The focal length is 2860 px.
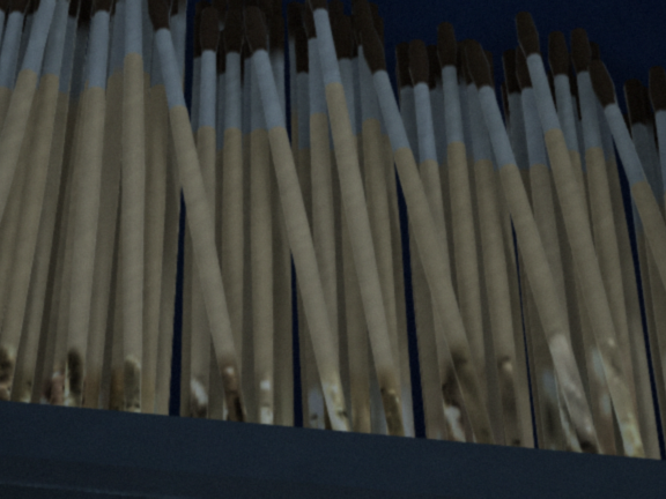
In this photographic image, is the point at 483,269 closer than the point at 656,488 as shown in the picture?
No

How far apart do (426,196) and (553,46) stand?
6.6cm

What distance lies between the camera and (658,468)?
1.941 feet

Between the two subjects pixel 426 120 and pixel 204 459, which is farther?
pixel 426 120

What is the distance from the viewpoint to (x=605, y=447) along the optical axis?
692 millimetres

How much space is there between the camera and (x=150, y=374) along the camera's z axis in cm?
68.9

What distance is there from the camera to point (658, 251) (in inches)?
28.46

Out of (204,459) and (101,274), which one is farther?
(101,274)

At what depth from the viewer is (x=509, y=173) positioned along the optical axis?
73.2 centimetres

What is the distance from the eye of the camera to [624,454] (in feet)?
2.27

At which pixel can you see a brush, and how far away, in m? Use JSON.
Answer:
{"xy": [132, 303], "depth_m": 0.694}

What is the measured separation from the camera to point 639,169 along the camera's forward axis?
739mm

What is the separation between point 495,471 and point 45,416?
0.10 meters

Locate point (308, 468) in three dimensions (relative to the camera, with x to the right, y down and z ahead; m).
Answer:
(-0.005, 0.045, 0.591)

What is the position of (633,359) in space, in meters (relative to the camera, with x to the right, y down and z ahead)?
(0.075, 0.028, 0.716)

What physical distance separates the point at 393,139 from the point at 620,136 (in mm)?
60

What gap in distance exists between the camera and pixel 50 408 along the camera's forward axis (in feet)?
1.97

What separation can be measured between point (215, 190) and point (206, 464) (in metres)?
0.16
